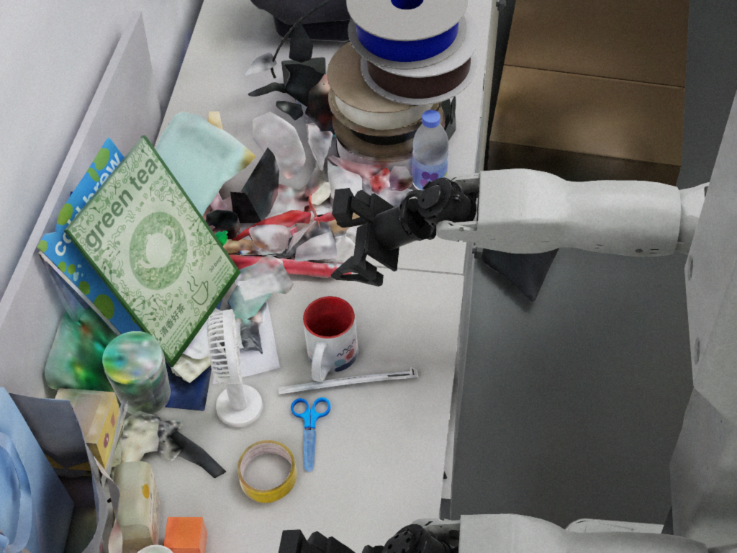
Prompt: I'm wondering how far the blue scissors at (x=307, y=415) is from the white mug at (x=321, y=328).
(A) 0.15 m
(B) 0.08 m
Response: A

Prompt: Find the distance between the translucent jar at (x=124, y=366) and the camera.
(A) 1.07 m
(B) 1.72 m
Response: B

Prompt: What's the 3D distance the dark grey strip at (x=193, y=454) to the surface at (x=370, y=274)?
(A) 0.08 m
(B) 0.38 m
(C) 0.14 m
(D) 0.23 m
Response: B

Prompt: Kindly provide the distance between the clear bottle at (x=430, y=170) and the green box at (x=170, y=305).
(A) 0.52 m
(B) 1.72 m
(C) 0.94 m
Response: A

